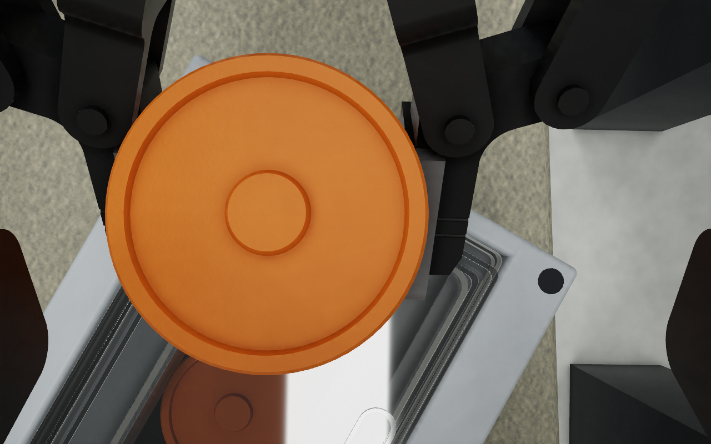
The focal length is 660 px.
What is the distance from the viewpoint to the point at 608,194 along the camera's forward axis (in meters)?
1.024

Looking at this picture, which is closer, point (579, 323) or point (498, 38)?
point (498, 38)

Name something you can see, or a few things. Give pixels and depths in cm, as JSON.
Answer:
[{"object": "orange cylinder", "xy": [280, 159], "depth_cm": 10.0}]

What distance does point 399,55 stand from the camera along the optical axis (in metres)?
0.309

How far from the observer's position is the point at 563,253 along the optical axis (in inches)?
40.15

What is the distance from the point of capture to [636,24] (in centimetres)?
10.1

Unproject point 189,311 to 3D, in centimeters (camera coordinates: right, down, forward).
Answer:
(-2.5, 1.3, 9.9)

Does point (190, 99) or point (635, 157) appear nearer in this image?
point (190, 99)

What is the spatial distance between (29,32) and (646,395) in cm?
83.7

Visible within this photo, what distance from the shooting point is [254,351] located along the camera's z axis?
99 mm

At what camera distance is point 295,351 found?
0.323 ft

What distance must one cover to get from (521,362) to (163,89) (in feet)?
0.659

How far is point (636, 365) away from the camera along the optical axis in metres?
1.010

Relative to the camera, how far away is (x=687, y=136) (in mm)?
1030

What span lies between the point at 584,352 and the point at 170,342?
1009 millimetres

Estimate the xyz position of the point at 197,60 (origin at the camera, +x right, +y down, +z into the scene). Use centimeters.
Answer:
(-5.0, -5.2, 21.1)

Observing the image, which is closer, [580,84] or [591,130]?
[580,84]
